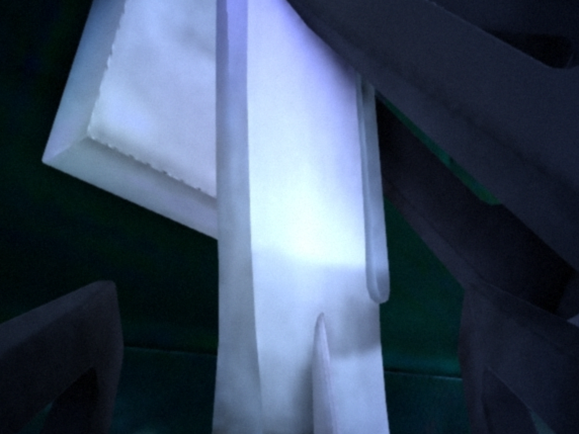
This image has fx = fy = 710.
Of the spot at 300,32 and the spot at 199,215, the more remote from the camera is the spot at 199,215.
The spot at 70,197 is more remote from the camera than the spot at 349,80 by one hundred thirty-two millimetres.
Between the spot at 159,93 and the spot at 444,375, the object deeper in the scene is the spot at 444,375.
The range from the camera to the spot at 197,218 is two hundred fifty-seven millimetres.
